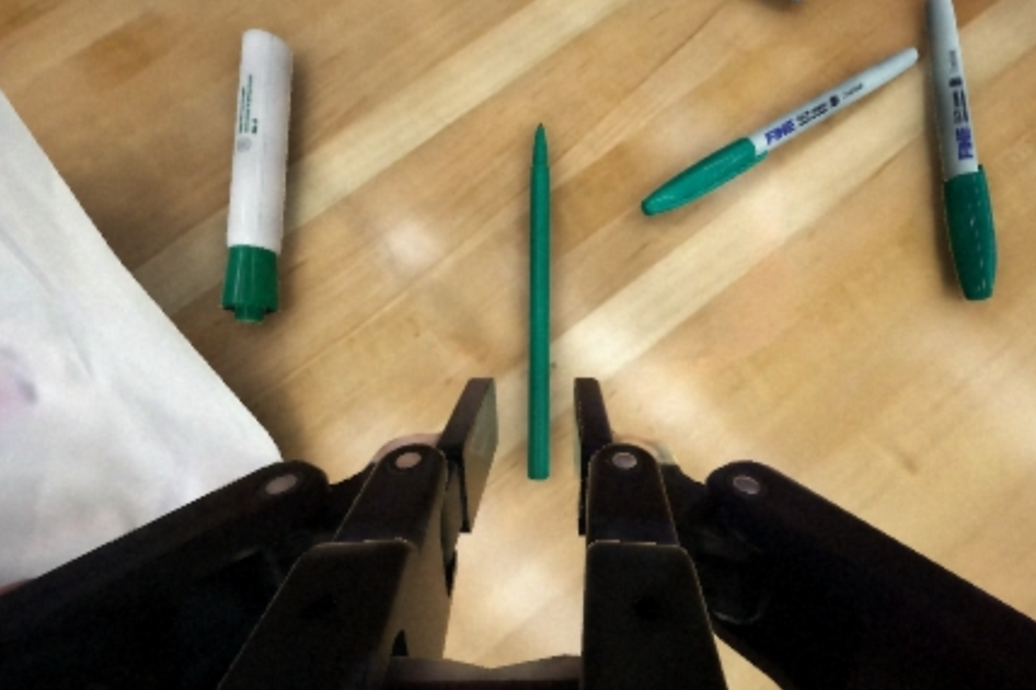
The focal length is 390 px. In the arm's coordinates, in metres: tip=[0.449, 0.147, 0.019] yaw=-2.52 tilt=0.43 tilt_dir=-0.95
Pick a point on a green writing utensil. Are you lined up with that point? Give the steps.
Green writing utensil: at (540, 407)
Going straight down, the gripper lands at: (539, 401)
Gap right in the image ≈ 0.000 m
Gap up in the image ≈ -0.003 m
Image right, in the arm's axes = (cos(yaw), sin(yaw)) = (cos(-2.52), sin(-2.52)) = (-0.813, -0.582)
Image up, in the arm's axes = (-sin(yaw), cos(yaw)) = (0.582, -0.813)
Move = gap right × image right + gap up × image up = 0.000 × (-0.813, -0.582) + (-0.003) × (0.582, -0.813) = (-0.002, 0.002) m
New position = tip + move = (0.449, 0.147) + (-0.002, 0.002) = (0.447, 0.149) m
Distance to move = √((-0.002)² + 0.002²) = 0.003 m
Lined up (within 0.02 m)? 0.003 < 0.02, so yes
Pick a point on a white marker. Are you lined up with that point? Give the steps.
White marker: at (260, 71)
Going straight down, the gripper lands at: (539, 401)
Gap right in the image ≈ -0.114 m
Gap up in the image ≈ 0.131 m
Image right, in the arm's axes = (cos(yaw), sin(yaw)) = (cos(-2.52), sin(-2.52)) = (-0.813, -0.582)
Image up, in the arm's axes = (-sin(yaw), cos(yaw)) = (0.582, -0.813)
Move = gap right × image right + gap up × image up = -0.114 × (-0.813, -0.582) + 0.131 × (0.582, -0.813) = (0.169, -0.040) m
New position = tip + move = (0.449, 0.147) + (0.169, -0.040) = (0.618, 0.107) m
Distance to move = √(0.169² + (-0.040)²) = 0.174 m
Lined up (within 0.02 m)? 0.174 ≥ 0.02, so no
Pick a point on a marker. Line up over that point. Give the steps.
Marker: at (952, 95)
Going straight down, the gripper lands at: (539, 401)
Gap right in the image ≈ 0.173 m
Gap up in the image ≈ 0.128 m
Image right, in the arm's axes = (cos(yaw), sin(yaw)) = (cos(-2.52), sin(-2.52)) = (-0.813, -0.582)
Image up, in the arm's axes = (-sin(yaw), cos(yaw)) = (0.582, -0.813)
Move = gap right × image right + gap up × image up = 0.173 × (-0.813, -0.582) + 0.128 × (0.582, -0.813) = (-0.066, -0.205) m
New position = tip + move = (0.449, 0.147) + (-0.066, -0.205) = (0.383, -0.058) m
Distance to move = √((-0.066)² + (-0.205)²) = 0.215 m
Lined up already (within 0.02 m)? 0.215 ≥ 0.02, so no
